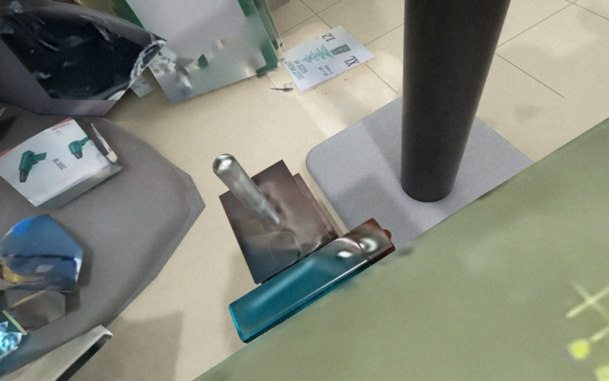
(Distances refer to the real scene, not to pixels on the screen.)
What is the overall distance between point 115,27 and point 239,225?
1124 millimetres

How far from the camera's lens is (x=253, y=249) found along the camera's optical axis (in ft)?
0.61

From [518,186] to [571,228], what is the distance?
2.7 centimetres

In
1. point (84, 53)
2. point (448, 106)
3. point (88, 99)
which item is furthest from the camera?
point (88, 99)

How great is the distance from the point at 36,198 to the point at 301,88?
3.522 ft

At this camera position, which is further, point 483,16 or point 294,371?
point 483,16

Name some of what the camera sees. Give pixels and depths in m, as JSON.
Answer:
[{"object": "printed white sheet", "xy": [328, 52], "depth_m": 1.538}, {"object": "power tool carton", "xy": [80, 162], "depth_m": 1.039}, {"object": "dark metal block", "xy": [285, 207], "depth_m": 0.194}]

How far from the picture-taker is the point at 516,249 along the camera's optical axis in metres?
0.14

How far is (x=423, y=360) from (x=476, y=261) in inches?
1.91

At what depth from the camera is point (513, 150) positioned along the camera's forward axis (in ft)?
2.65

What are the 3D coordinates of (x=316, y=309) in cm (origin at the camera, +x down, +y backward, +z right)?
(5.6, -15.0, 0.6)

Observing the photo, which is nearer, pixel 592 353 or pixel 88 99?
pixel 592 353

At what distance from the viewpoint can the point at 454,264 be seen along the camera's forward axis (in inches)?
5.68

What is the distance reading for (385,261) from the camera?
0.500ft

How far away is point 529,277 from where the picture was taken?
13.5cm

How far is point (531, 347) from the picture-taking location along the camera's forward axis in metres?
0.12

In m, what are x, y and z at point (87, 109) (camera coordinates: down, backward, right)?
(-0.325, -1.282, -0.867)

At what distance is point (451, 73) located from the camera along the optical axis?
0.45 meters
